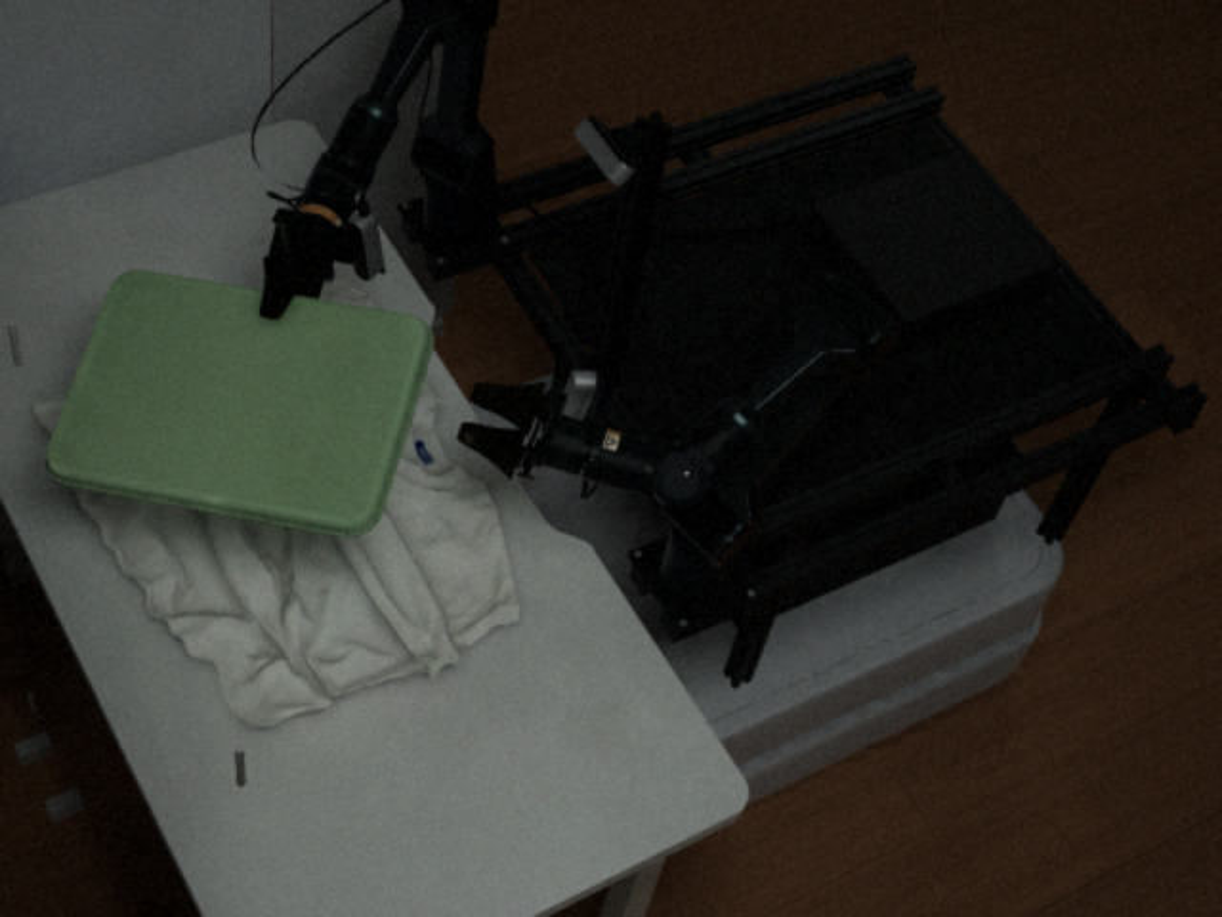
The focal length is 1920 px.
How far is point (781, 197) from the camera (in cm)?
268.5
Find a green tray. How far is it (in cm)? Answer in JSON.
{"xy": [323, 415], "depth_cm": 199.5}
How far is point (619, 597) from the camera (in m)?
2.291
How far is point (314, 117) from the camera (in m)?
2.755
